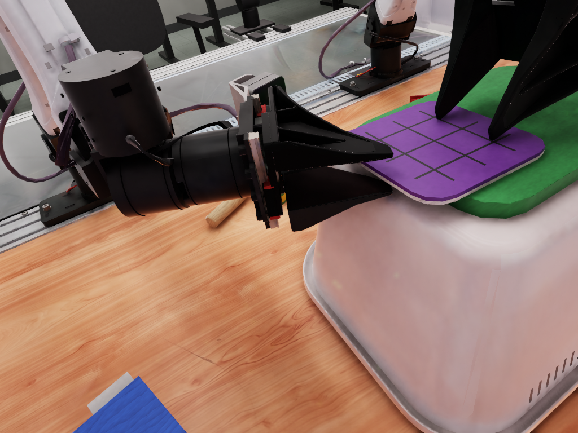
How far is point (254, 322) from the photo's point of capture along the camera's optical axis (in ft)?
1.439

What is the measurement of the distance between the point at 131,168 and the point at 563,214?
0.986ft

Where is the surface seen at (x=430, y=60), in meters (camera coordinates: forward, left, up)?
(0.922, -0.323, 0.358)

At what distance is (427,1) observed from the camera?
3.535 feet

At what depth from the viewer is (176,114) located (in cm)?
43.4

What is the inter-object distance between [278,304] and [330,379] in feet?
0.348

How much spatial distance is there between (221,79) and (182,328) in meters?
0.726

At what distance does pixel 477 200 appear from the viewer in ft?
0.861

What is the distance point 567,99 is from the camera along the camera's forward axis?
0.356 m

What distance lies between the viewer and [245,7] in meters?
1.269

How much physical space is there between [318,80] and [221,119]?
0.803ft

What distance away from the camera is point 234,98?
372mm

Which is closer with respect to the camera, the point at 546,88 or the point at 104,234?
the point at 546,88

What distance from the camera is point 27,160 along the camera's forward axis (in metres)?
0.814

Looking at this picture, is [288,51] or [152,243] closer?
[152,243]

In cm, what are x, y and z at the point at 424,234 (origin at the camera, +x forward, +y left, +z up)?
(27.9, -9.4, -1.3)

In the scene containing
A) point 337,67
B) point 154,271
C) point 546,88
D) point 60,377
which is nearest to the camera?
point 546,88

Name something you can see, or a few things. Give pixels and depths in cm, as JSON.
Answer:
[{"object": "rod", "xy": [218, 212], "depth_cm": 56.7}]
